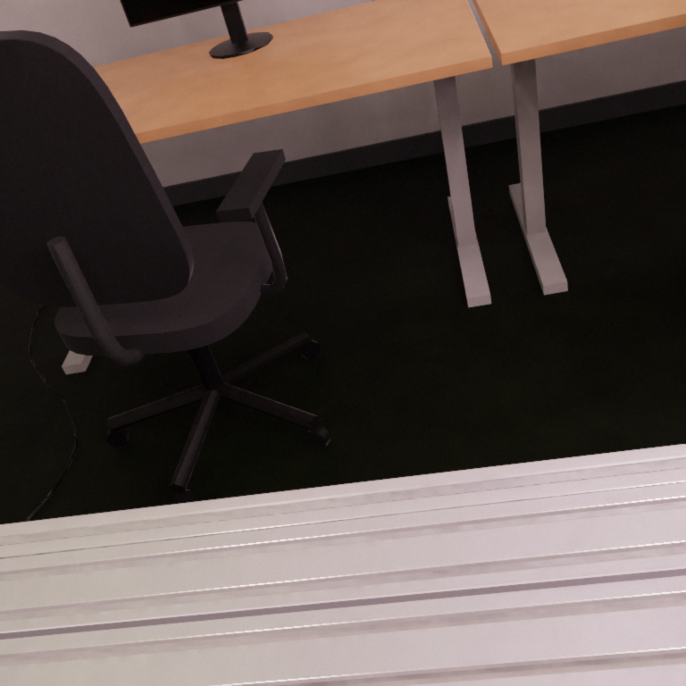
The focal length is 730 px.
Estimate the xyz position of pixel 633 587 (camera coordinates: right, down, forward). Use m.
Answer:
(0.204, 0.171, 0.515)

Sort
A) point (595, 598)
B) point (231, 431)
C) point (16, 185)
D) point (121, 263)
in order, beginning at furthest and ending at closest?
point (231, 431), point (121, 263), point (16, 185), point (595, 598)

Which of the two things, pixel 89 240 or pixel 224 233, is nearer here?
pixel 89 240

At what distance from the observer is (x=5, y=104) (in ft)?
3.892

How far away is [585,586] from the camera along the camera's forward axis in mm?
523

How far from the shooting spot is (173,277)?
143.3cm

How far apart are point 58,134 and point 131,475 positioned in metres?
1.004

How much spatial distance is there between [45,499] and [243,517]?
4.831ft

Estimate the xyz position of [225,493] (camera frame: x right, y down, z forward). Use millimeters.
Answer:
(-289, 371, 1809)

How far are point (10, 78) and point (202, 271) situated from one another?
648 mm

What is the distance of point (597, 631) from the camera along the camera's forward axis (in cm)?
49.6

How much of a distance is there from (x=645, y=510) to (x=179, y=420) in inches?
65.03

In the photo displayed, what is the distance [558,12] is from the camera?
1.813 m

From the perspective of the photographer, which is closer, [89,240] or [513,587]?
[513,587]

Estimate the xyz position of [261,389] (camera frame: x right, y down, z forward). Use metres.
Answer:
(-0.233, 0.134, 2.094)

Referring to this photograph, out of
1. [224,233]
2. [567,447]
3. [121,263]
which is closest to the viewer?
[121,263]

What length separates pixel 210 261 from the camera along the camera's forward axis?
1.745m

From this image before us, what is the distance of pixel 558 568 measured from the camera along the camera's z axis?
0.538m

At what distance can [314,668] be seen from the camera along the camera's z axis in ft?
1.691

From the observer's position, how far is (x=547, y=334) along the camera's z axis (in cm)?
200.4

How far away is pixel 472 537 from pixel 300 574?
13.8 cm

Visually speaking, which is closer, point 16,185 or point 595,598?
point 595,598

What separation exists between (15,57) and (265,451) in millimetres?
1095
